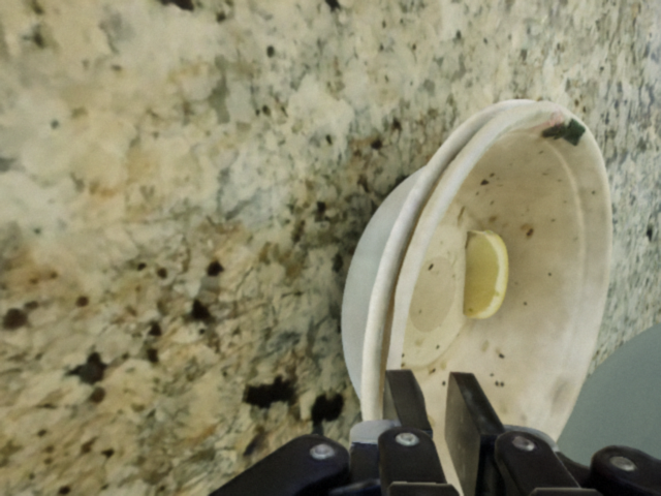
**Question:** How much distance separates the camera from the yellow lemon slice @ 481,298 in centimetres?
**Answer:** 33.5

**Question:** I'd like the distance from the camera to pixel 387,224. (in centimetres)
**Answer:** 24.7

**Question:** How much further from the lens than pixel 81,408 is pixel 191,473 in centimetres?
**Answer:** 3.7

